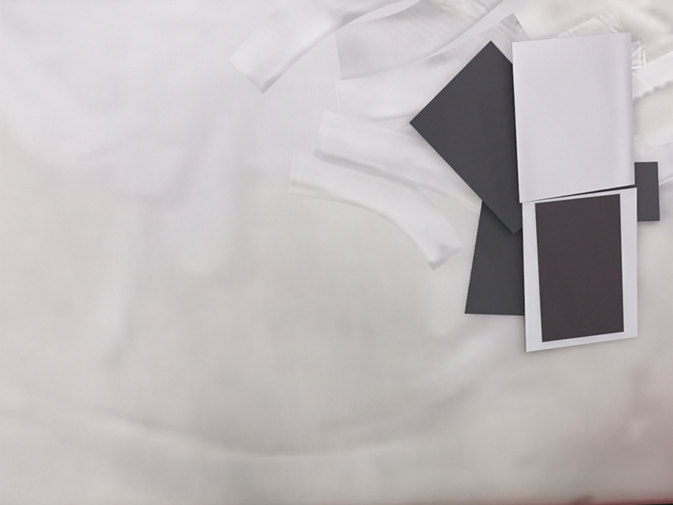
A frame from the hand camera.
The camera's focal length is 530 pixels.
Measured from the camera, the spot at 616,133 is 327 mm away.
The spot at 571,336 appears at a camera distance of 343 mm.
The distance between the lens and the spot at 456,108 is 324 mm.
